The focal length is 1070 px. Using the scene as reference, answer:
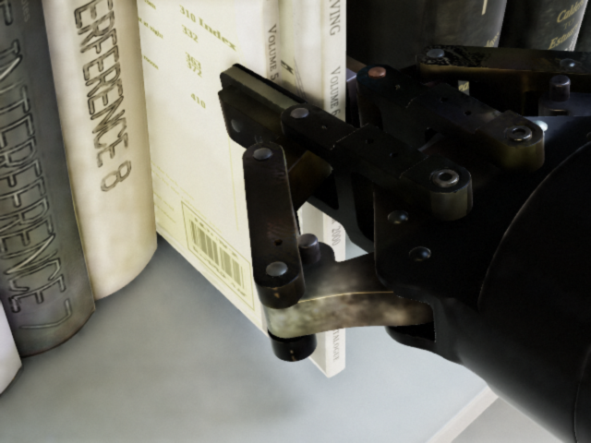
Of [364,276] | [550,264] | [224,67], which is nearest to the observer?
[550,264]

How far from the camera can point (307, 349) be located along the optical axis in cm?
26.1

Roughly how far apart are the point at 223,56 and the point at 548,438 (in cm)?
61.1

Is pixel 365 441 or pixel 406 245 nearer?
pixel 406 245

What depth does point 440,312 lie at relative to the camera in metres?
0.244

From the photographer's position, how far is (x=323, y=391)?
1.404 ft

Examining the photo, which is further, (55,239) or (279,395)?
(279,395)

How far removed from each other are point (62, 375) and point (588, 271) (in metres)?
0.267

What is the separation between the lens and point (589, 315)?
0.696 feet

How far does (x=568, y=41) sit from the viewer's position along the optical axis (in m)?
0.443

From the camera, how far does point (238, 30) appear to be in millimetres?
320

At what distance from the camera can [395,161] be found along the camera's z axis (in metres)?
0.269

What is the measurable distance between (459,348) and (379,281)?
0.080 feet

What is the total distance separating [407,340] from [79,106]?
6.50 inches

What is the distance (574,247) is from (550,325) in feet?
0.054

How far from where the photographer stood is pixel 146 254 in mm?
458

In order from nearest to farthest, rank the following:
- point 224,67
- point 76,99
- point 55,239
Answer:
point 224,67 → point 76,99 → point 55,239

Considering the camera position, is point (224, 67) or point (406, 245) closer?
point (406, 245)

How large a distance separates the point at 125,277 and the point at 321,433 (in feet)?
0.351

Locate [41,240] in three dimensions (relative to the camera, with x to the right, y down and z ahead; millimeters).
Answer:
(-92, 7, 387)

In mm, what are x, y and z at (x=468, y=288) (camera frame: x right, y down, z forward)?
(39, 15, 241)

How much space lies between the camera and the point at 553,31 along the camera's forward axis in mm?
428

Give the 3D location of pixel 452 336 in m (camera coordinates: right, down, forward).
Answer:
(0.036, 0.026, 0.245)
